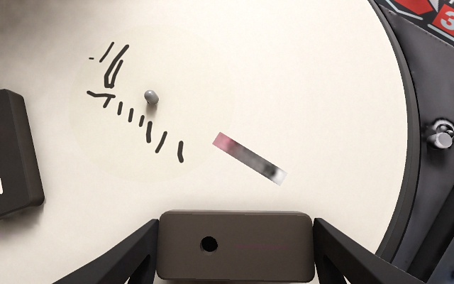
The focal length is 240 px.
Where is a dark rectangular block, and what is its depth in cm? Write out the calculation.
Location: (255, 255)
Edges: (157, 244), (313, 247)
Apparent size = √((313 − 157)² + (247 − 244)²) = 156 px
Actual size ≈ 6.8 cm
Depth = focal length × actual size ÷ apparent size = 240 × 6.8 ÷ 156 = 10.5 cm
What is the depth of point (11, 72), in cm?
15.1
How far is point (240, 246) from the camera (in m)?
0.107
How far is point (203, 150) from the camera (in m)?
0.140
